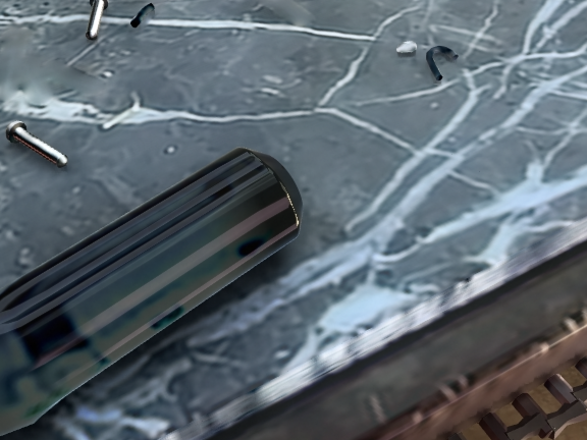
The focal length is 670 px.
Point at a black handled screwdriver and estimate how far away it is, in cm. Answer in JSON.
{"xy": [233, 210], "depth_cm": 10.5}
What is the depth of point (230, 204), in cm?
10.6
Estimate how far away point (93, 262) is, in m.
0.101
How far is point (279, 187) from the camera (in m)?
0.108
